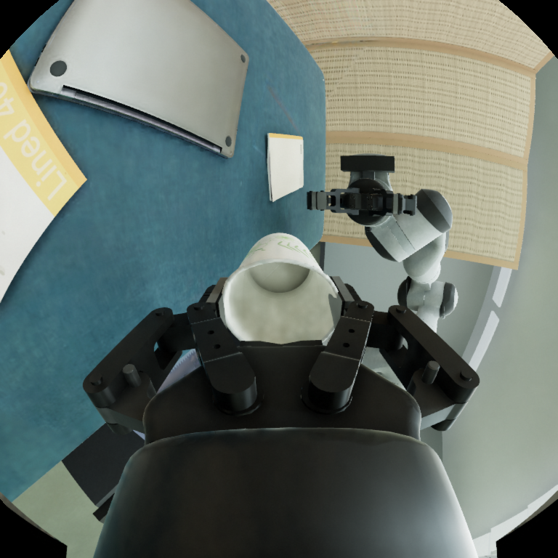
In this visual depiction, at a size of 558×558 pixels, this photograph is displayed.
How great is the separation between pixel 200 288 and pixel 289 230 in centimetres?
35.1

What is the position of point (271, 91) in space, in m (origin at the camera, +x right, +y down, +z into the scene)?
(-0.016, -0.401, 0.418)

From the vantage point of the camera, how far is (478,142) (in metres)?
0.724

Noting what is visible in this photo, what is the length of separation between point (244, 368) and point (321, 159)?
2.968 feet

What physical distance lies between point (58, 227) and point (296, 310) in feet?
0.709

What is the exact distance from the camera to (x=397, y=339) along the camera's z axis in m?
0.105

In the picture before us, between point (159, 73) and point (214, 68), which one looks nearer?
point (159, 73)

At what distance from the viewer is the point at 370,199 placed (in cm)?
29.7

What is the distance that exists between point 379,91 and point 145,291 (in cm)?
117.4

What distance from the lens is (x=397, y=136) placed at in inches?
35.36

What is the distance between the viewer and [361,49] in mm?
690

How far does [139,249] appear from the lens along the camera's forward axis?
0.238m

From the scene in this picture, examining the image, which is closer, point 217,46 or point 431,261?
point 217,46

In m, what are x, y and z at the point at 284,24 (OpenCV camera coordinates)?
(0.014, -0.655, 0.384)

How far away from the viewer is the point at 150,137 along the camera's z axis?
8.37 inches

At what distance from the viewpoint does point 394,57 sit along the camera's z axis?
655 mm

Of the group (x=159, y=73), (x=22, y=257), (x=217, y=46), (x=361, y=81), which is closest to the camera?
(x=22, y=257)
